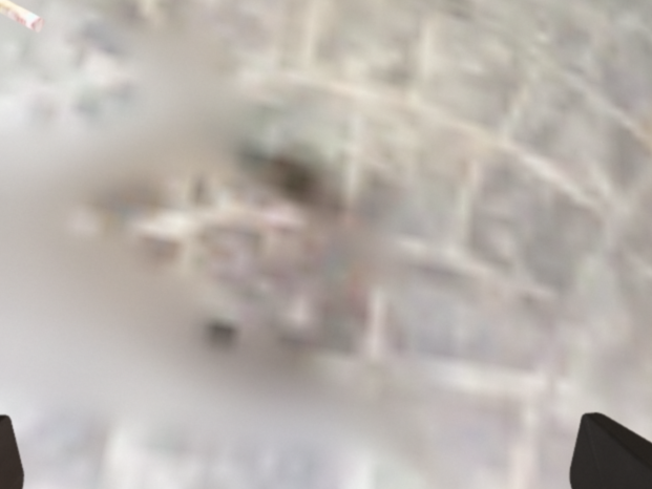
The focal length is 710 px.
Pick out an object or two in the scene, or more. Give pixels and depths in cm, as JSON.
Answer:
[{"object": "cigarette butt", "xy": [19, 17], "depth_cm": 58.8}]

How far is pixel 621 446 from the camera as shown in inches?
3.86

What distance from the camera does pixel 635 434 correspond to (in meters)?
0.10

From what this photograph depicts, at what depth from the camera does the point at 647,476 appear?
0.299ft

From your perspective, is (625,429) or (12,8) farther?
(12,8)

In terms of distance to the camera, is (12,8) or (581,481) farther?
(12,8)

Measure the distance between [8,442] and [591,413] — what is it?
9.0cm

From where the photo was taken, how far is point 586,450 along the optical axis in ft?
0.36

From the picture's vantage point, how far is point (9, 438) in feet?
0.36

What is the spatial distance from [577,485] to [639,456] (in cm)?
2.3

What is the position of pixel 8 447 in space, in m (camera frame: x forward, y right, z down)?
(0.110, -0.049, 0.031)

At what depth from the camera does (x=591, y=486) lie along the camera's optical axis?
10.9 cm

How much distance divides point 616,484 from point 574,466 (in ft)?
0.05

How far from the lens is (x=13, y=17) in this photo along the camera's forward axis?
58.9 cm

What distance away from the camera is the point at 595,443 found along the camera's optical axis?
10.7cm

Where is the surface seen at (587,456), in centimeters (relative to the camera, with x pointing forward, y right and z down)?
(11.0, 4.0, 3.3)
